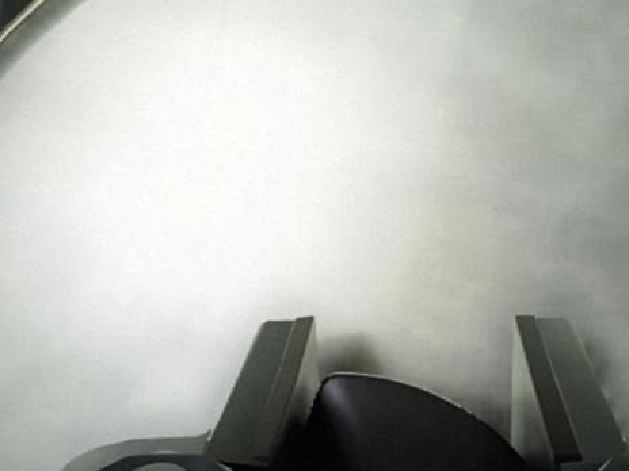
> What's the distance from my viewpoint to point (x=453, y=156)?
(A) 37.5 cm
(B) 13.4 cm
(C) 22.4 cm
B
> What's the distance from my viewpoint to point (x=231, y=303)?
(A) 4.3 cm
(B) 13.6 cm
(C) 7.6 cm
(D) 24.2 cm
B
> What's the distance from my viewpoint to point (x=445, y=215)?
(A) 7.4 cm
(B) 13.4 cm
B
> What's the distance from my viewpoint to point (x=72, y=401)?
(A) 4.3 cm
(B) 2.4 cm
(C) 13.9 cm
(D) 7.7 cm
C
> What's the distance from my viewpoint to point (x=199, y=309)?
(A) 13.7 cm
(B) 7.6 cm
A
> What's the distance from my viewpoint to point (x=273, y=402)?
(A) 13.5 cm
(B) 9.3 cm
B
